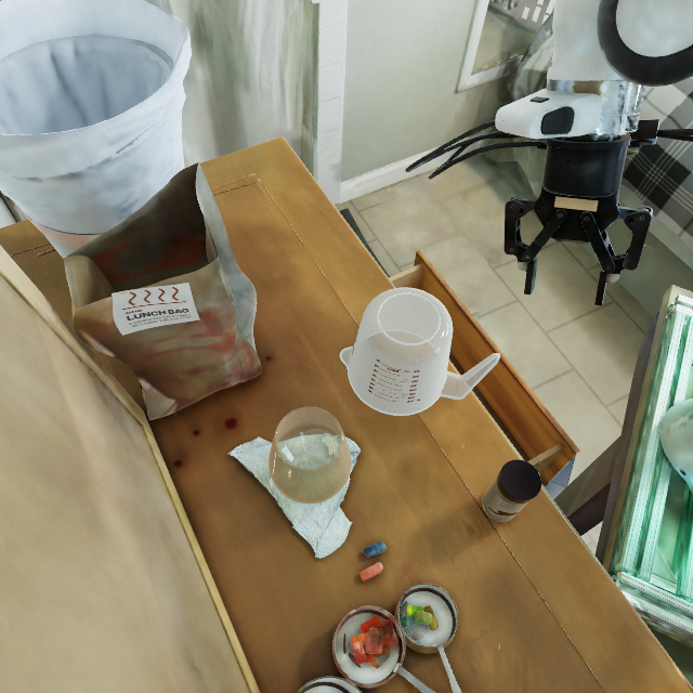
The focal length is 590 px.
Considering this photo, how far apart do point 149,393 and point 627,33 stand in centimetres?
56.4

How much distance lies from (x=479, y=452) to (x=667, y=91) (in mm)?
1284

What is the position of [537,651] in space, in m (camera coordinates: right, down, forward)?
(0.198, 0.316, 0.611)

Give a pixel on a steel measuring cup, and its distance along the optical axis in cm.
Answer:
[443,613], 62.3 cm

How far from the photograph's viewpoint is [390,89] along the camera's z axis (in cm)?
187.0

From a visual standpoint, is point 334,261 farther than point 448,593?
Yes

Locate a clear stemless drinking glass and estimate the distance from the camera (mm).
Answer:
[309, 442], 695 mm

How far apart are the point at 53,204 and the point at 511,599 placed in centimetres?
63.0

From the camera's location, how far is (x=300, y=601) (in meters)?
0.63

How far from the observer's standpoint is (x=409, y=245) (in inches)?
80.94

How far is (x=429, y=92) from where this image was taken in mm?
1968

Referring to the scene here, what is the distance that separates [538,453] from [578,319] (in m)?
0.88

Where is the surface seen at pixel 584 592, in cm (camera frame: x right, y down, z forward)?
(25.9, 26.9, 64.3)

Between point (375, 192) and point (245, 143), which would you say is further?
point (375, 192)

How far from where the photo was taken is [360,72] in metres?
1.76

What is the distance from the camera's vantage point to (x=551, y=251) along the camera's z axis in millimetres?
2065

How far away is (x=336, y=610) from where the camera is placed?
62.4 cm

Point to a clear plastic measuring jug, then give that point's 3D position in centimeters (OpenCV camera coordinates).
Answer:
[387, 354], at (4.5, 0.9, 66.0)

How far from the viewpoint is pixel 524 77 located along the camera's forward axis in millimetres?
1815

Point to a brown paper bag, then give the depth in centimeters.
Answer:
[192, 285], 53.0 centimeters

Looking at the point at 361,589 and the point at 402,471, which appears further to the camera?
the point at 402,471
